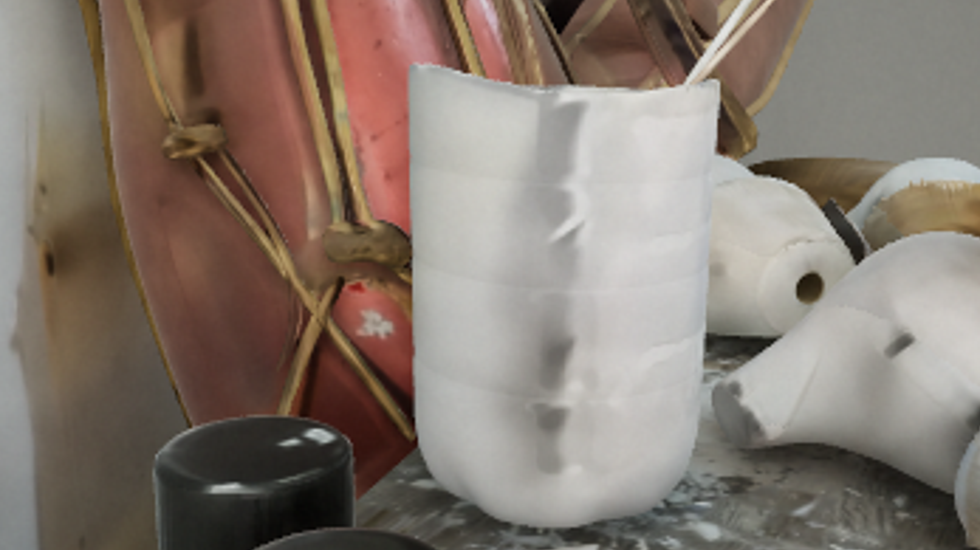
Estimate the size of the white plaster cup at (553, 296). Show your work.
Real span ~ 13.5 cm
Endpoints: (542, 527), (564, 85)
Apparent span = sqrt((564 - 542)**2 + (527 - 85)**2) = 443 px
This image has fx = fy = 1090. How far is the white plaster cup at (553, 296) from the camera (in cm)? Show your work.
Depth = focal length * real span / apparent span = 1090 * 13.5 / 443 = 33.2 cm
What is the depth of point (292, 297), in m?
0.579
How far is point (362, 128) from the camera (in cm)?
59.3
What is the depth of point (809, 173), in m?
1.243
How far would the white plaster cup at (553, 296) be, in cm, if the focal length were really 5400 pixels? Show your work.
Depth = focal length * real span / apparent span = 5400 * 13.5 / 443 = 164.6 cm
